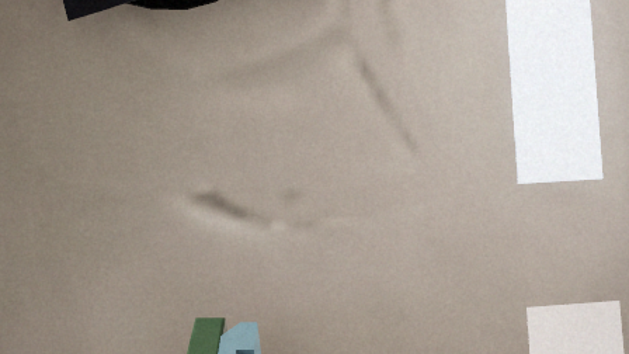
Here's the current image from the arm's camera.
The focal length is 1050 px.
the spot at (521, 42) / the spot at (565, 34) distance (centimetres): 0.9
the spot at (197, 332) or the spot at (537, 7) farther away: spot at (537, 7)
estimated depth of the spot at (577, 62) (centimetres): 20.0
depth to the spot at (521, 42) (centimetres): 20.1
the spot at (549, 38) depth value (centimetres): 20.1
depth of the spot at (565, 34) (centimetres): 20.1
